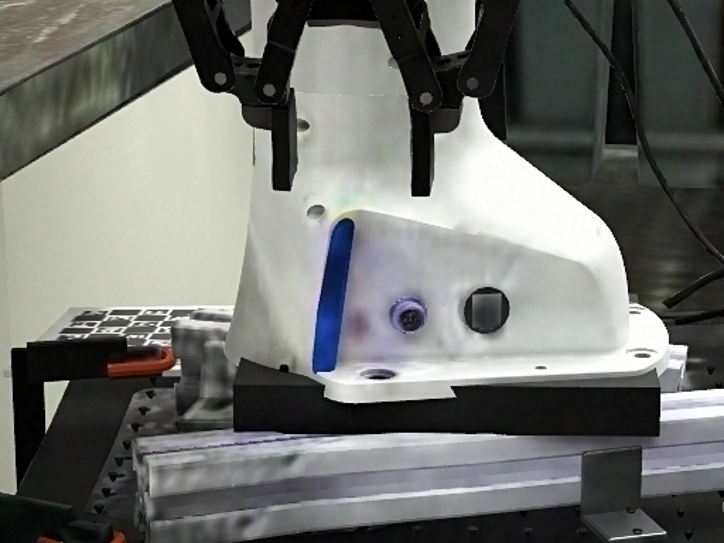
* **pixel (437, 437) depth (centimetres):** 117.1
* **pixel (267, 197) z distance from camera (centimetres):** 120.5
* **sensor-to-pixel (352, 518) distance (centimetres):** 116.8
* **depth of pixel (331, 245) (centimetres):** 116.9
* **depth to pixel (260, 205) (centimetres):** 121.2
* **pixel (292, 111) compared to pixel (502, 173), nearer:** pixel (292, 111)
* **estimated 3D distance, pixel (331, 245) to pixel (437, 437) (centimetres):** 10.4
